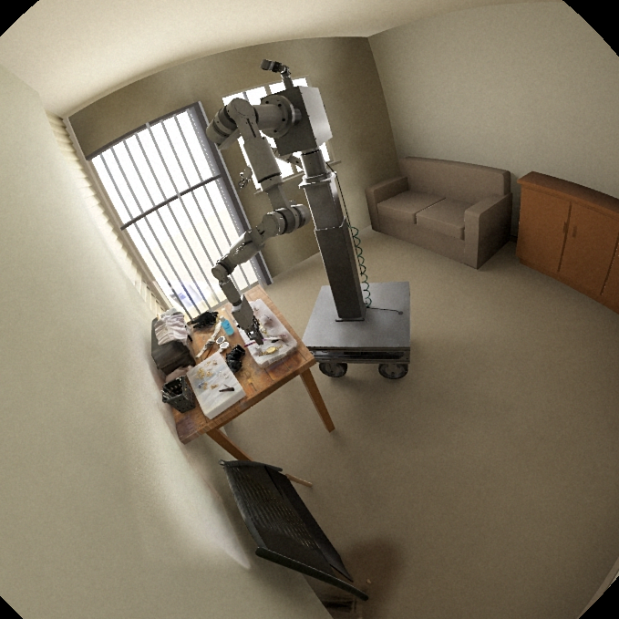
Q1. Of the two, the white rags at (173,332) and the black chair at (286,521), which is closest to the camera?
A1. the black chair

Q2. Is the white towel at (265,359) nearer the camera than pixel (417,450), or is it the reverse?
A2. the white towel at (265,359)

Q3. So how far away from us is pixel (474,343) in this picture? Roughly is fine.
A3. about 173 cm

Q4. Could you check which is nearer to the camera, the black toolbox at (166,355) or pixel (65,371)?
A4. pixel (65,371)

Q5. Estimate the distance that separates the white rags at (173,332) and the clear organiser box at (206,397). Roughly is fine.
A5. about 37 cm

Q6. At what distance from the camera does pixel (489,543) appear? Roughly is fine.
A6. about 80 cm

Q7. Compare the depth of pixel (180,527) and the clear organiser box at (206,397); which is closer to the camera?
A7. pixel (180,527)

